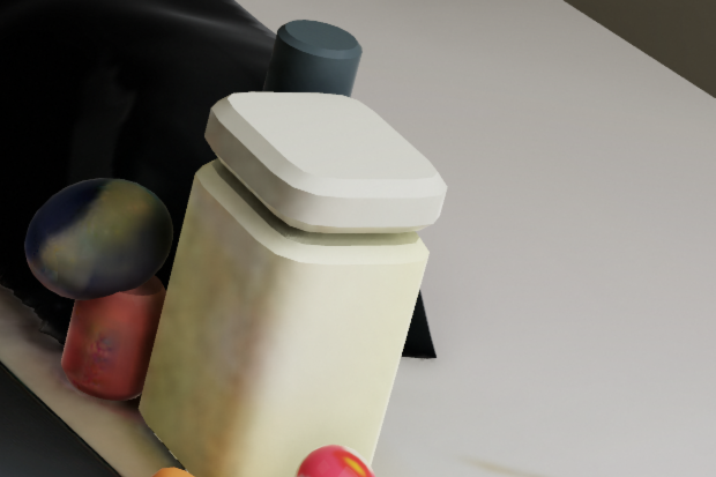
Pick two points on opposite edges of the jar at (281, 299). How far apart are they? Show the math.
Real size ≈ 5.6 cm
Opposite edges: (171, 273), (407, 330)
Apparent size = √((407 − 171)² + (330 − 273)²) = 243 px
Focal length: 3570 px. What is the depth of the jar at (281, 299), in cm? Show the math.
Distance = focal length × real size ÷ apparent size = 3570 × 5.6 ÷ 243 = 82.3 cm
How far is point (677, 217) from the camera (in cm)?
101.2
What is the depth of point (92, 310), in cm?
81.7
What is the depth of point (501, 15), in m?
1.132
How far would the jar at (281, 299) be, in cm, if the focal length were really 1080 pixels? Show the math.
Distance = focal length × real size ÷ apparent size = 1080 × 5.6 ÷ 243 = 24.9 cm
